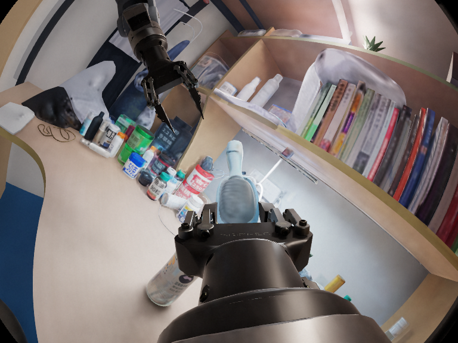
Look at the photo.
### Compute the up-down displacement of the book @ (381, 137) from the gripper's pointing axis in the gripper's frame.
up: 107 mm

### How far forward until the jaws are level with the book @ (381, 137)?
120 mm

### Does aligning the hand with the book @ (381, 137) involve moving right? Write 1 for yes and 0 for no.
1

